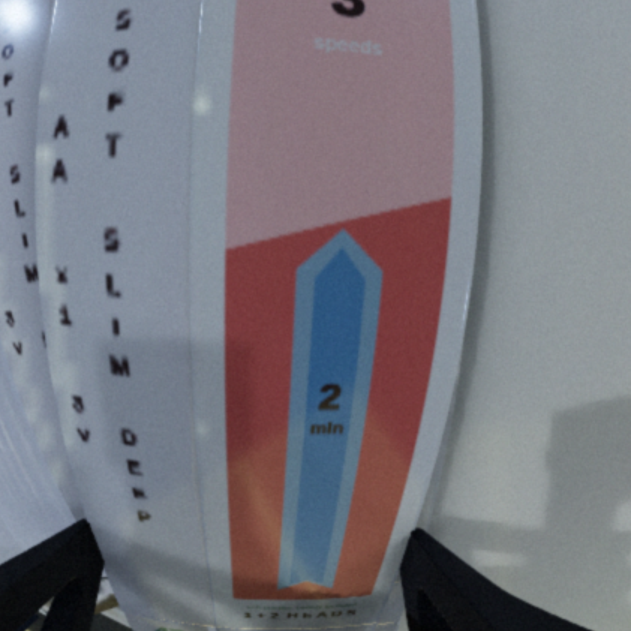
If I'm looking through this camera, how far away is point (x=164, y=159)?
2.1 inches
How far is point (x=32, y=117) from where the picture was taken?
2.4 inches
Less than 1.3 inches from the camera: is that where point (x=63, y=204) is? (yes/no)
no
